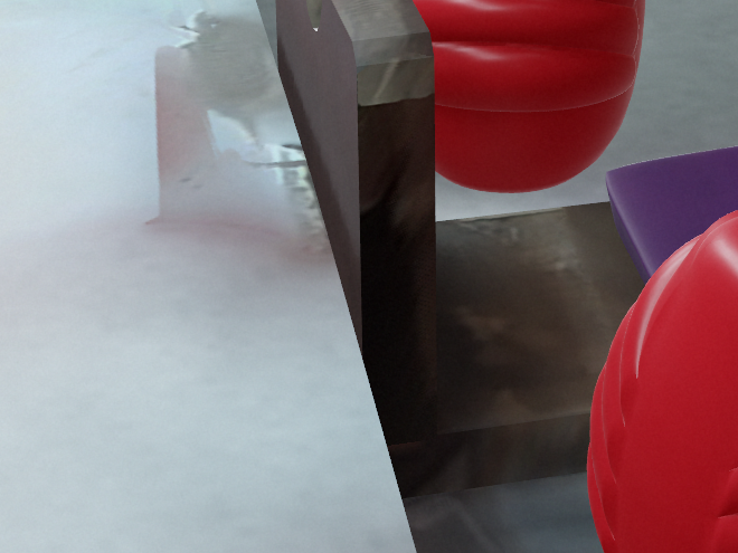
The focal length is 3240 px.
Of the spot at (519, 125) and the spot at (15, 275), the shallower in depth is the spot at (15, 275).
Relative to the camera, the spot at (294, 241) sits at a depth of 32.2 inches.
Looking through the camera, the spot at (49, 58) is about 36.0 inches away.
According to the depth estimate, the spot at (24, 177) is 33.5 inches from the camera.
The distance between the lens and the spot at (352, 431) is 29.2 inches.
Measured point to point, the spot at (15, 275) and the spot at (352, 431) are 4.4 inches apart.
